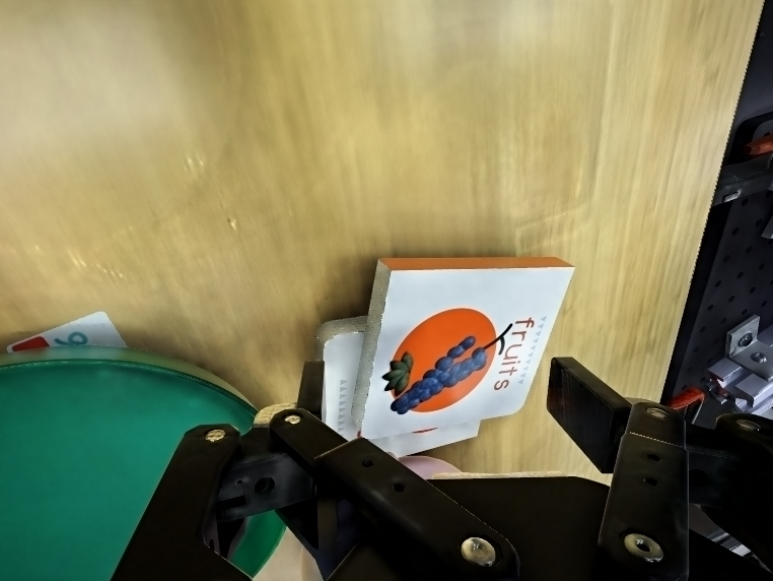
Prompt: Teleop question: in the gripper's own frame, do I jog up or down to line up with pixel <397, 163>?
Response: up

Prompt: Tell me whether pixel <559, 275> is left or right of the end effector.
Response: right

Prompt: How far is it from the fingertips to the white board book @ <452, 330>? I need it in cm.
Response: 3.8

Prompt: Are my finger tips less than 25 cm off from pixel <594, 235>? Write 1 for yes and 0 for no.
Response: 1

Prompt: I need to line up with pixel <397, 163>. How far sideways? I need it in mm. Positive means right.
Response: -12

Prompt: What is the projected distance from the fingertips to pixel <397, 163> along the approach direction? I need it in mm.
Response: 36

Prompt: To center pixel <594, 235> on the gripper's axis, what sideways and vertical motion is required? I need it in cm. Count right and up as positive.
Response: [10.6, 3.8]

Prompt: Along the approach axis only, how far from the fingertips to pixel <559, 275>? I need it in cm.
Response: 5.0

